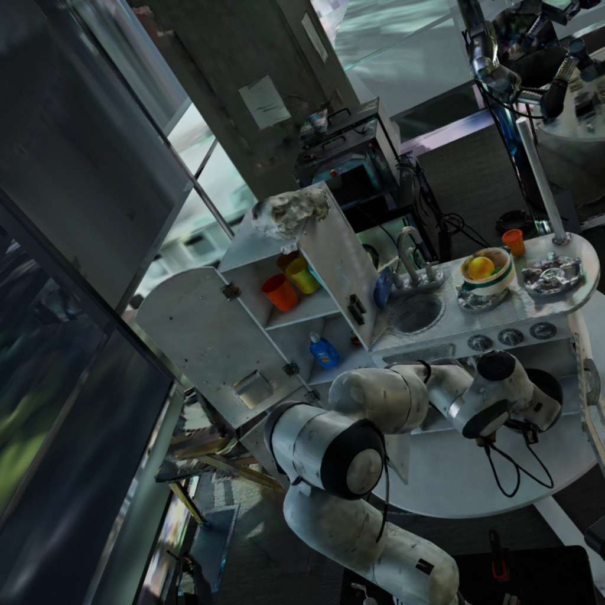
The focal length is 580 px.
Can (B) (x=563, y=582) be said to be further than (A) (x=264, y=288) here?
No

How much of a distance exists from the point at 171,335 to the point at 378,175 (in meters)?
1.693

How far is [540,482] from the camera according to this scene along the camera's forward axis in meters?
1.070

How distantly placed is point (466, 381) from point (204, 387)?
787mm

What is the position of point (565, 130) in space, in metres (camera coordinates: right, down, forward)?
(1.219, -0.797, 2.705)

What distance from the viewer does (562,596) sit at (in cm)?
125.1

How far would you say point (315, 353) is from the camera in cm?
169.7

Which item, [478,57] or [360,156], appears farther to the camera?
[360,156]

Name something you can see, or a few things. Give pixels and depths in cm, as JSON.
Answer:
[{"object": "sink basin", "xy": [426, 307], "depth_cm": 162.7}, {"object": "cloth", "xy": [287, 208], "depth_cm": 144.2}, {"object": "orange cup", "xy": [282, 286], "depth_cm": 155.8}, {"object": "black boxy equipment", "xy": [389, 195], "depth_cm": 297.7}, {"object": "blue detergent bottle", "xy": [319, 348], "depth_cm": 167.8}]

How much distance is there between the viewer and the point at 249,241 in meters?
1.521

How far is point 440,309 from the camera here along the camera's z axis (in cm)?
158.3

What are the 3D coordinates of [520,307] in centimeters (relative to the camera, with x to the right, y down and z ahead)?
(52.0, 1.2, 139.2)

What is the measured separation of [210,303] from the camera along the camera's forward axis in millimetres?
1537

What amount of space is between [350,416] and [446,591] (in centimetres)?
35.9

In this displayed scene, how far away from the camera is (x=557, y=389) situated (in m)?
1.420

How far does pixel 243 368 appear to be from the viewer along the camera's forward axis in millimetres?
1657

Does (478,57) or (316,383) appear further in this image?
(478,57)

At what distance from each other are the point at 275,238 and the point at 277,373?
0.451 metres
